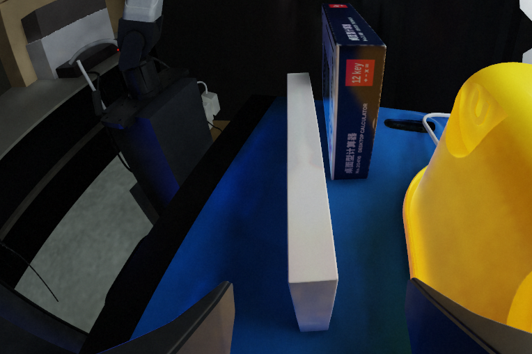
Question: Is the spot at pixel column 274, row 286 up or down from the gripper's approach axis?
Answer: To aim directly at the spot at pixel column 274, row 286, the end effector must shift, in its own frame, down.

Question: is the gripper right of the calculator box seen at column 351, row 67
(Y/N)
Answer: N.

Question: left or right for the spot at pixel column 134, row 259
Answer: From what I can see, left.

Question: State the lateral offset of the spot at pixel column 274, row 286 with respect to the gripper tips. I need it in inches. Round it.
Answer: 1 inch to the left to line up with the spot at pixel column 274, row 286.

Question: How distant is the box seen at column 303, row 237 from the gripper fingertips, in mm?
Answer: 36 millimetres, roughly.

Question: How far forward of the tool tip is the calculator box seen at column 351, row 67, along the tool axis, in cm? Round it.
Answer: Approx. 11 centimetres.

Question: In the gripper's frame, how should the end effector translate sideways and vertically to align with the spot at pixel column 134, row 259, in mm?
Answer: To center the spot at pixel column 134, row 259 on the tool axis, the gripper moves 157 millimetres left and 46 millimetres down.

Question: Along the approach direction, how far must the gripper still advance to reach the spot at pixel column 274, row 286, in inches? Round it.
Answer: 5 inches more.

